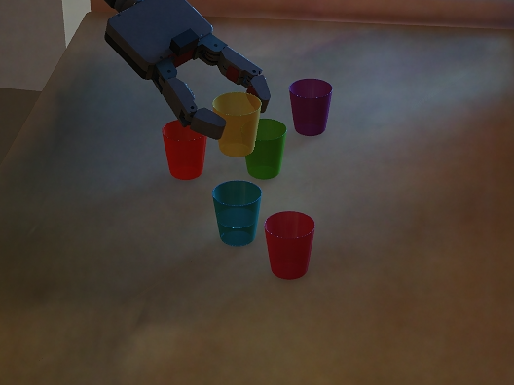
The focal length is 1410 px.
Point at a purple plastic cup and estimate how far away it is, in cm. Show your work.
Position in the image: (314, 106)
Opposite edges: (311, 78), (311, 136)
Size in pixels = 136 − 78 = 58 px
Actual size ≈ 10.6 cm
Distance from the camera = focal length × actual size / size in pixels = 1410 × 10.6 / 58 = 257.7 cm
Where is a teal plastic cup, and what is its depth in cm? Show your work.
Position in the image: (236, 207)
Opposite edges: (237, 179), (237, 245)
Size in pixels = 245 − 179 = 66 px
Actual size ≈ 10.6 cm
Distance from the camera = focal length × actual size / size in pixels = 1410 × 10.6 / 66 = 226.5 cm
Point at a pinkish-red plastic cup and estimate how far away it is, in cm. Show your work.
Position in the image: (291, 254)
Opposite edges: (289, 210), (289, 280)
Size in pixels = 280 − 210 = 70 px
Actual size ≈ 10.6 cm
Distance from the camera = focal length × actual size / size in pixels = 1410 × 10.6 / 70 = 213.5 cm
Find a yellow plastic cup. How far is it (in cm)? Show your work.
Position in the image: (237, 104)
Opposite edges: (237, 92), (237, 157)
Size in pixels = 157 − 92 = 65 px
Actual size ≈ 10.7 cm
Distance from the camera = focal length × actual size / size in pixels = 1410 × 10.7 / 65 = 232.1 cm
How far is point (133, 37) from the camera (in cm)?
225.2
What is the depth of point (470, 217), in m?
2.304
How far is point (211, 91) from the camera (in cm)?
268.2
